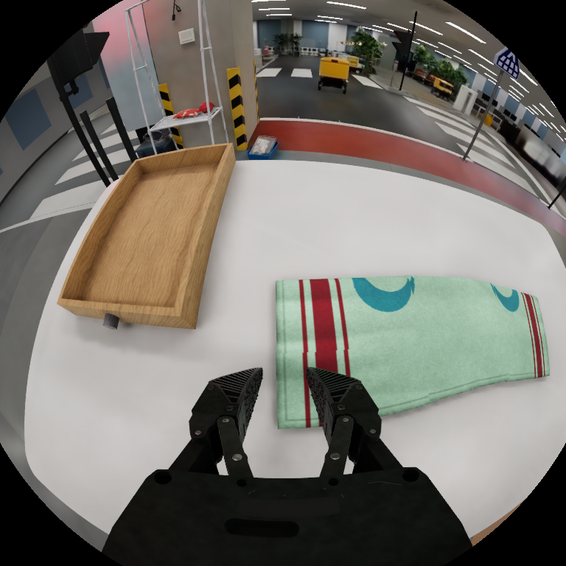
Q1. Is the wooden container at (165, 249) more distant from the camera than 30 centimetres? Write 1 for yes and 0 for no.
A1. 0

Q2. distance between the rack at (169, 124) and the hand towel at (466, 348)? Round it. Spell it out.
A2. Two hundred centimetres.

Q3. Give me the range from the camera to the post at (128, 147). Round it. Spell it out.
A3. One hundred twenty-two centimetres.

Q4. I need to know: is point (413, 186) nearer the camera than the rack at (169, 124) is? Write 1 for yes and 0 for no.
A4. 1

